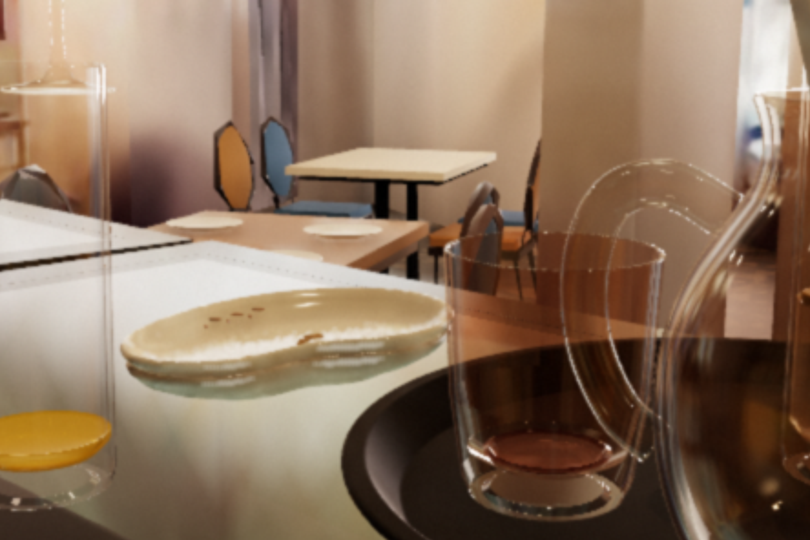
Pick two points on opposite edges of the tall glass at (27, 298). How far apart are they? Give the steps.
Physical size ≈ 16.7 cm
Opposite edges: (22, 60), (33, 510)
Size in pixels = sqrt((33 - 22)^2 + (510 - 60)^2) = 450 px
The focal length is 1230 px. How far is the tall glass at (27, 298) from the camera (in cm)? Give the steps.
Depth = focal length * physical size / size in pixels = 1230 * 16.7 / 450 = 45.6 cm
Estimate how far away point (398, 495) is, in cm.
47.1
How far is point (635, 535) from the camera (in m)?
0.439
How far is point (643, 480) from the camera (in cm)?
49.2
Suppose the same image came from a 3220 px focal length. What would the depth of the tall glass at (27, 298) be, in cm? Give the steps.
Depth = focal length * physical size / size in pixels = 3220 * 16.7 / 450 = 119.5 cm
